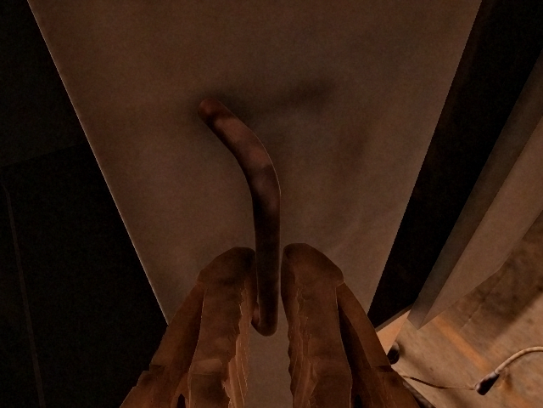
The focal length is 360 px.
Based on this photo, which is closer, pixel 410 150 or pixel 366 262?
pixel 410 150

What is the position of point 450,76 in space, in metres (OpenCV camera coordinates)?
(0.074, -0.053, 0.152)

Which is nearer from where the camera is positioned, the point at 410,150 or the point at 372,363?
the point at 372,363

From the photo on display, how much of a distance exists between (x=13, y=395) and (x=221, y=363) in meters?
0.320

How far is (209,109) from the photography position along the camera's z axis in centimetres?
9.3

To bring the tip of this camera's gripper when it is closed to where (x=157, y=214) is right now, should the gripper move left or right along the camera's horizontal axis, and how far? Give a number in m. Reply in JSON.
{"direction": "left", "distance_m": 0.034}

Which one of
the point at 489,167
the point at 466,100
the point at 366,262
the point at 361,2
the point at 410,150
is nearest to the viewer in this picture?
the point at 361,2

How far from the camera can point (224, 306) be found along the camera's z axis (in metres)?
0.090

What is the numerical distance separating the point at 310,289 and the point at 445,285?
33.0cm

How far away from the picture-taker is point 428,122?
6.50 inches

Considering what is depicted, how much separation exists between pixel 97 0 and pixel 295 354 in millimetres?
94

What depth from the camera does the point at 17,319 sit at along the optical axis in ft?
1.234

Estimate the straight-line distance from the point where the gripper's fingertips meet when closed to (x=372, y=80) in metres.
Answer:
0.070

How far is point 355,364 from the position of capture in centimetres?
8.2

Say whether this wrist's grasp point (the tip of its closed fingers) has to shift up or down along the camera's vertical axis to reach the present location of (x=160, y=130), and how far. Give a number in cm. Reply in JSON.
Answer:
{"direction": "up", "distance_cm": 3.6}

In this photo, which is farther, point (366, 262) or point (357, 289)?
point (357, 289)

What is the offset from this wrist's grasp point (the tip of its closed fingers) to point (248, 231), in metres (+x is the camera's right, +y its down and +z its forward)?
(-0.008, -0.006, 0.017)

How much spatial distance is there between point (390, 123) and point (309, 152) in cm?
4.2

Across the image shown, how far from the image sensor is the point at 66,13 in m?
0.069

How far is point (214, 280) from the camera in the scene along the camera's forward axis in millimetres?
99

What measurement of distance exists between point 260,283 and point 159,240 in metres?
0.036

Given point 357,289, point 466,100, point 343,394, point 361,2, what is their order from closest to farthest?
point 343,394, point 361,2, point 357,289, point 466,100

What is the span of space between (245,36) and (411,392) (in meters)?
0.889

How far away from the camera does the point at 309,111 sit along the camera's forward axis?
119 millimetres

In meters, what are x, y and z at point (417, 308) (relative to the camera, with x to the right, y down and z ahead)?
(0.169, 0.122, 0.424)

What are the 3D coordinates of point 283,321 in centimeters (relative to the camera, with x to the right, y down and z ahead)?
(0.7, 6.8, 21.2)

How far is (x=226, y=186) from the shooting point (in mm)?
120
